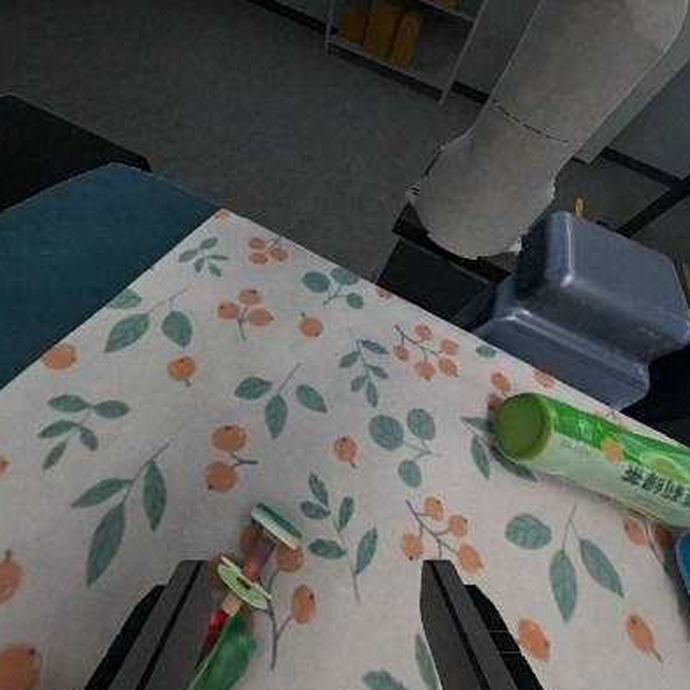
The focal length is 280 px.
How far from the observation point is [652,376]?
21.64 inches

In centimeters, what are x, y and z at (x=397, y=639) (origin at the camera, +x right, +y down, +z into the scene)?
(3.3, 20.8, 19.8)

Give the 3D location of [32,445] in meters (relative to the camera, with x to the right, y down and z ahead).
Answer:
(-0.236, 0.075, 0.186)

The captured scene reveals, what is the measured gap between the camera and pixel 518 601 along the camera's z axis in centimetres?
23.2

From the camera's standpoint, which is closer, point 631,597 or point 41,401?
point 41,401

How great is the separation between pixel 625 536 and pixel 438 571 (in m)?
0.336

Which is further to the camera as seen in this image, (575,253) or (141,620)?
(575,253)

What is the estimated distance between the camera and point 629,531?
291 mm

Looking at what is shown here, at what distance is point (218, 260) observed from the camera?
31.4 cm

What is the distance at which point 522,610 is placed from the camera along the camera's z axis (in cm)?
23.0

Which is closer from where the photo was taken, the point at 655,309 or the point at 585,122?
the point at 585,122

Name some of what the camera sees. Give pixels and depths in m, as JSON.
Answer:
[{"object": "green drink bottle", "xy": [669, 497], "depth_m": 0.257}, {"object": "colourful streamer toy", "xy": [230, 657], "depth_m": 0.165}]

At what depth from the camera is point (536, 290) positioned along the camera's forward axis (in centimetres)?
46.1

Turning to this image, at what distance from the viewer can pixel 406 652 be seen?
19.6cm

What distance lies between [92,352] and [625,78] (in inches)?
20.13

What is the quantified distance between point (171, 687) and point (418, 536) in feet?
0.715

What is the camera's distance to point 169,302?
27.2cm

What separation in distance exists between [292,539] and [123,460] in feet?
0.466
